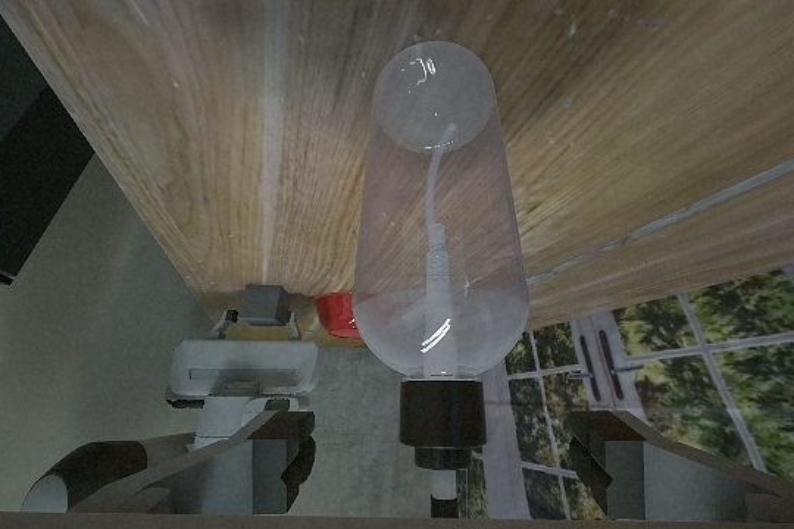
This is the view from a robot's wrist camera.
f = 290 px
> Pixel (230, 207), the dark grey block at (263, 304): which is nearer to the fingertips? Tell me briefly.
It would be pixel (230, 207).
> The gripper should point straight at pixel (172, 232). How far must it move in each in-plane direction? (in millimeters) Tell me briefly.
Slide 278 millimetres left and 88 millimetres up.
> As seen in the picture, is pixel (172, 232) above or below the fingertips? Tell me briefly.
Pixel (172, 232) appears above the fingertips in the picture.
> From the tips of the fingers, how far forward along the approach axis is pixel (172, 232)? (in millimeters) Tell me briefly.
211 millimetres forward.
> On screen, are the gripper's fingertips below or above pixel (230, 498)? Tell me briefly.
The gripper's fingertips appear above pixel (230, 498) in the image.
